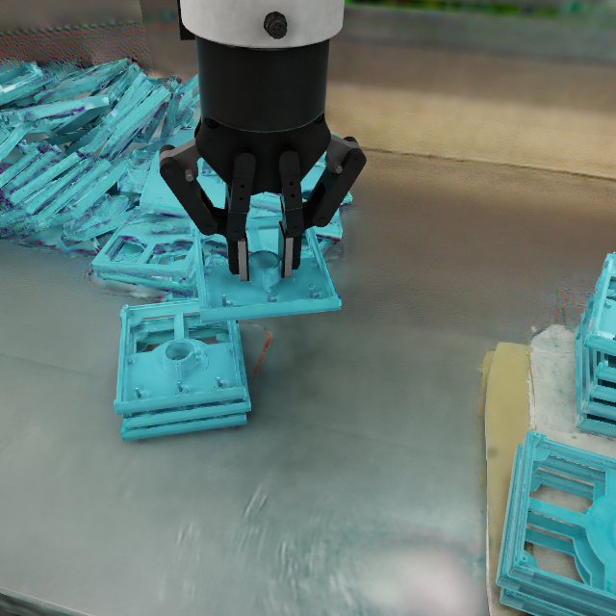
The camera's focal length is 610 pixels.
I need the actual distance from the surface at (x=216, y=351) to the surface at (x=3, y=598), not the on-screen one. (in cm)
22.4
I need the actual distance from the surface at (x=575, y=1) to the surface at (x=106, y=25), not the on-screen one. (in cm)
59.4
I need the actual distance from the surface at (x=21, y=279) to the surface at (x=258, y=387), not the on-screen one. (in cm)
29.5
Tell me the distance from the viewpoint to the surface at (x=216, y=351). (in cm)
50.9
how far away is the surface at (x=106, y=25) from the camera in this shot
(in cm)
84.0
